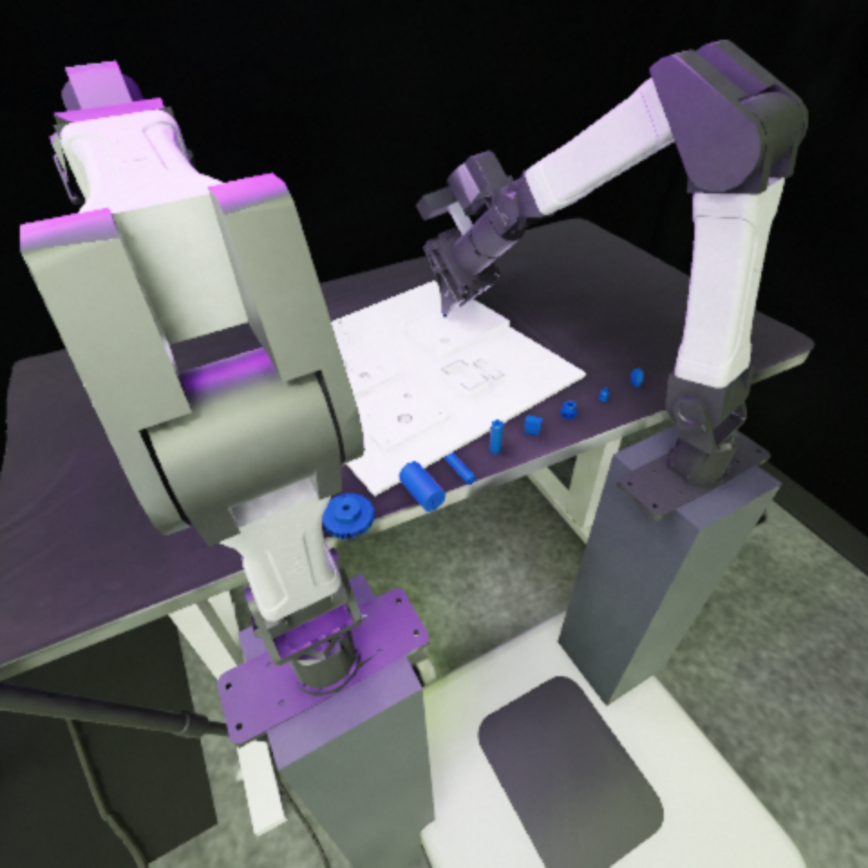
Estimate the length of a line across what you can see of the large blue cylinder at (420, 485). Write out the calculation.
Real size ≈ 6.6 cm
Edge pixels: (403, 466), (439, 506)
Apparent size = √((439 - 403)² + (506 - 466)²) = 54 px
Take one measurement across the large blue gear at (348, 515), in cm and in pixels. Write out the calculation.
Real size ≈ 5.4 cm
Edge pixels: (348, 494), (348, 538)
Apparent size = 538 - 494 = 44 px
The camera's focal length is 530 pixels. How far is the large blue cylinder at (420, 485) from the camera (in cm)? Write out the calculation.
Distance = focal length × real size / apparent size = 530 × 6.6 / 54 = 64.8 cm
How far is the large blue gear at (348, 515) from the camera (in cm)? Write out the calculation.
Distance = focal length × real size / apparent size = 530 × 5.4 / 44 = 65.0 cm
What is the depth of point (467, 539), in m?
1.533
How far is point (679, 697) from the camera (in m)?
1.201
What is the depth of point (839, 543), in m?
1.444
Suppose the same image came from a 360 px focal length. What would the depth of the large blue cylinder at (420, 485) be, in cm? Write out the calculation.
Distance = focal length × real size / apparent size = 360 × 6.6 / 54 = 44.0 cm
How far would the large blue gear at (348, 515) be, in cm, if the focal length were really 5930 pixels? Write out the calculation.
Distance = focal length × real size / apparent size = 5930 × 5.4 / 44 = 727.8 cm
